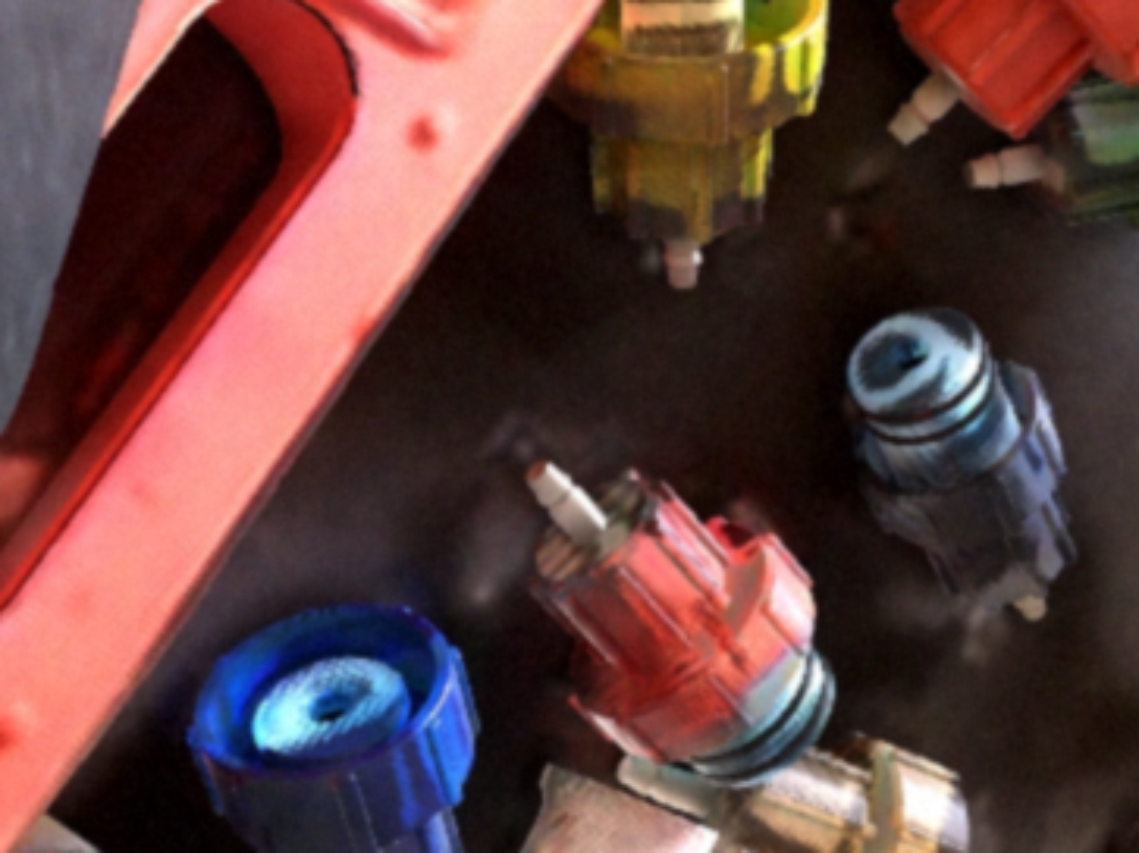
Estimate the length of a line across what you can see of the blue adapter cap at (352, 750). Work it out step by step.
Physical size ≈ 5.3 cm
Edges: (191, 745), (473, 755)
Apparent size = √((473 - 191)² + (755 - 745)²) = 282 px
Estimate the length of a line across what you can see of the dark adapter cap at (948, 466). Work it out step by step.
Physical size ≈ 4.7 cm
Edges: (857, 477), (1060, 454)
Apparent size = √((1060 - 857)² + (477 - 454)²) = 204 px
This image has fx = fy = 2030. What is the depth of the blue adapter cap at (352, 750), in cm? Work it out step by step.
Distance from the camera = focal length · physical size / apparent size = 2030 · 5.3 / 282 = 38.2 cm
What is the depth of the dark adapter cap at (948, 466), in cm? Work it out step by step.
Distance from the camera = focal length · physical size / apparent size = 2030 · 4.7 / 204 = 46.8 cm
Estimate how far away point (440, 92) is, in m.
0.360
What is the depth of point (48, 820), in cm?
38.5
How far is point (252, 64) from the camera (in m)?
0.391
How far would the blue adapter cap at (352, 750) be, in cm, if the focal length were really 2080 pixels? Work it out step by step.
Distance from the camera = focal length · physical size / apparent size = 2080 · 5.3 / 282 = 39.1 cm
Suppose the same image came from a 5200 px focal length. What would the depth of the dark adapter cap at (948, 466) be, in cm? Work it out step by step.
Distance from the camera = focal length · physical size / apparent size = 5200 · 4.7 / 204 = 119.8 cm
